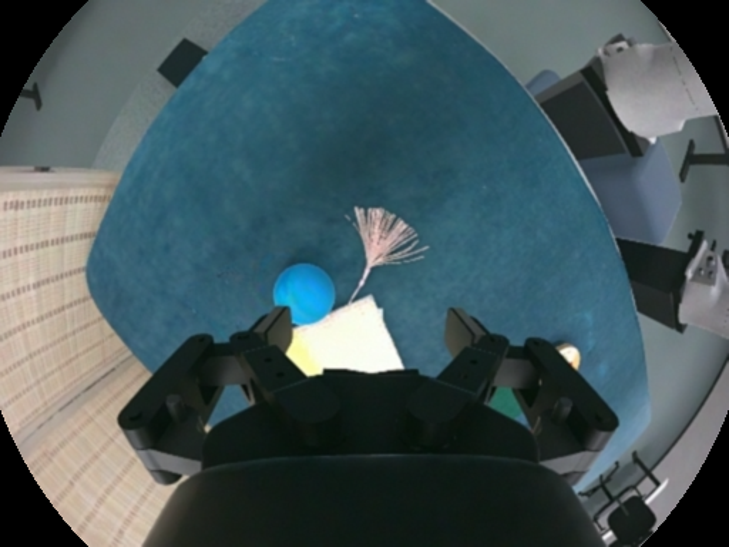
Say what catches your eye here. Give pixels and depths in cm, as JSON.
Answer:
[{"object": "blue ball", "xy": [308, 288], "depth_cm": 24.4}]

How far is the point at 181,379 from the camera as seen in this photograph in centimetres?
6.5

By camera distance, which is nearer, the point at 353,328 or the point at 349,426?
the point at 349,426

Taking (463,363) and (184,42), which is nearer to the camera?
(463,363)

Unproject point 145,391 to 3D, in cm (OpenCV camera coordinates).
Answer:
(-6.5, 3.5, 5.5)

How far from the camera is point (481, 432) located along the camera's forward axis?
52mm

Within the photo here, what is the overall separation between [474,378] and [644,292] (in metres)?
0.768

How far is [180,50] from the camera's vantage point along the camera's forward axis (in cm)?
76.6

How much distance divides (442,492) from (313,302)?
0.773ft

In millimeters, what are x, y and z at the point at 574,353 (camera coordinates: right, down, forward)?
(312, 120, 300)

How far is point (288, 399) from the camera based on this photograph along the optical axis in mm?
54

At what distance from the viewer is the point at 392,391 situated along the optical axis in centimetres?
7.0

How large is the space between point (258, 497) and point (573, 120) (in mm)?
575

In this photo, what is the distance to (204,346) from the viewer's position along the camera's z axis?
8.6 cm

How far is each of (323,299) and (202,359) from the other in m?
0.172

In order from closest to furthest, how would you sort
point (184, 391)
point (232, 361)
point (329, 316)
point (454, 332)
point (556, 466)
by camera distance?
point (556, 466), point (184, 391), point (232, 361), point (454, 332), point (329, 316)

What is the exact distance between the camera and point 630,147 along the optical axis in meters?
0.250

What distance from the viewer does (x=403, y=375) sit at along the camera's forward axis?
79 mm
